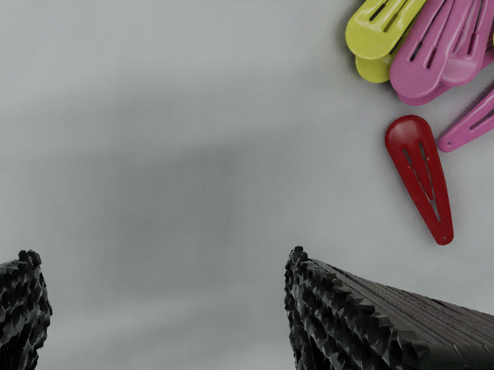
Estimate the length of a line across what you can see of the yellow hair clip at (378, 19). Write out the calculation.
Physical size ≈ 1.2 cm
Edges: (360, 7), (401, 35)
Size in pixels = √((401 − 360)² + (35 − 7)²) = 50 px
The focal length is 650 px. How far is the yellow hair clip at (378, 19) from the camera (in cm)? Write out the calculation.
Depth = focal length × physical size ÷ size in pixels = 650 × 1.2 ÷ 50 = 15.6 cm
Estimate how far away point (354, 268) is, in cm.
20.6
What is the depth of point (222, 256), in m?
0.203
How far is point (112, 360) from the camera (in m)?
0.219
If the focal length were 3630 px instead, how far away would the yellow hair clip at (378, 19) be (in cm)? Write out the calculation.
Depth = focal length × physical size ÷ size in pixels = 3630 × 1.2 ÷ 50 = 87.1 cm
